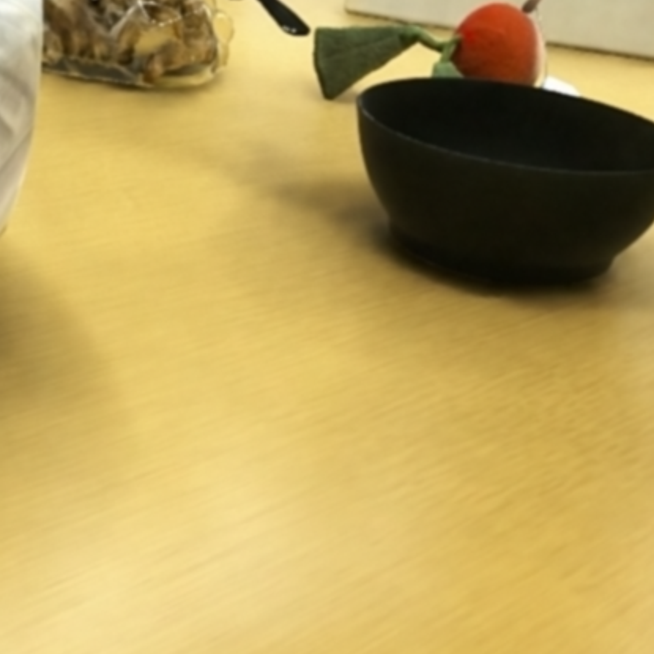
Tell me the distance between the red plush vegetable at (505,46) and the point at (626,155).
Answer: 0.213 m
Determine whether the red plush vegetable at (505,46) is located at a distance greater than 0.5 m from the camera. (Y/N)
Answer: Y
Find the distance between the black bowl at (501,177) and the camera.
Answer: 0.498 m
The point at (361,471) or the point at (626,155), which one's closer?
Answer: The point at (361,471)
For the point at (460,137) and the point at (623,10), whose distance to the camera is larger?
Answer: The point at (623,10)
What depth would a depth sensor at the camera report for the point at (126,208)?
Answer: 0.579 m
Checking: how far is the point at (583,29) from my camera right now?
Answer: 1.104 m
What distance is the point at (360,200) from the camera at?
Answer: 0.632 m
